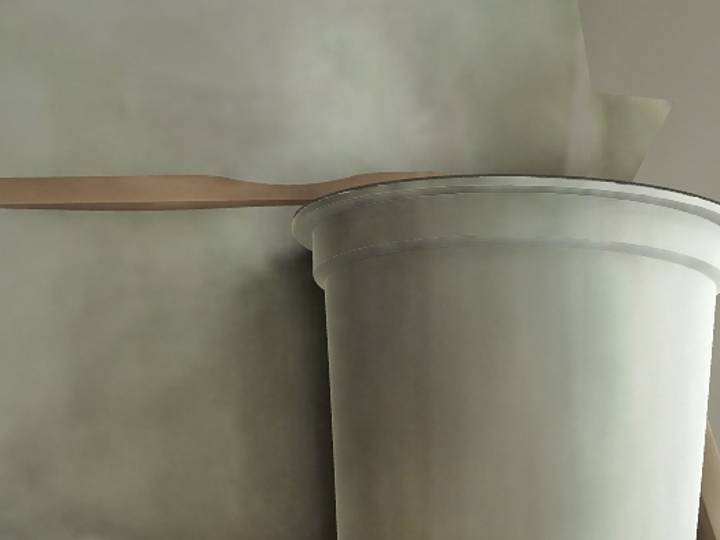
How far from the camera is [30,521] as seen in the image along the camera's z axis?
1.952 ft

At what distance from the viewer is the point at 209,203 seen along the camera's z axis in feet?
2.055

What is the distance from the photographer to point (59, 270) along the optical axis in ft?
2.024

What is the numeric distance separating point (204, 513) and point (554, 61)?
0.231 ft

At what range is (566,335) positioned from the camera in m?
0.595

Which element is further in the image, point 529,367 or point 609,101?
point 609,101

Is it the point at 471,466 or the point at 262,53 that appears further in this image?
the point at 262,53

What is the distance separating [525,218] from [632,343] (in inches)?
0.69

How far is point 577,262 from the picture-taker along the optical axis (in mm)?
596

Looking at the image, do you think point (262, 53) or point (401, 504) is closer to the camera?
point (401, 504)

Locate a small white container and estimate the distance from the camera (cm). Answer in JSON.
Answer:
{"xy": [596, 318], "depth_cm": 59.6}

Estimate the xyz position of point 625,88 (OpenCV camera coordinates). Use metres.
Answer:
(0.035, -0.024, 0.740)

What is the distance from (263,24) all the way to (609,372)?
0.069 metres

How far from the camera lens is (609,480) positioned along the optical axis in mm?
594

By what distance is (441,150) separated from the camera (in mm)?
640

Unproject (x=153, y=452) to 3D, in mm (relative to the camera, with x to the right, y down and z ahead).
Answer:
(-22, 20, 611)

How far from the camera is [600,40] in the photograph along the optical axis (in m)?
0.744
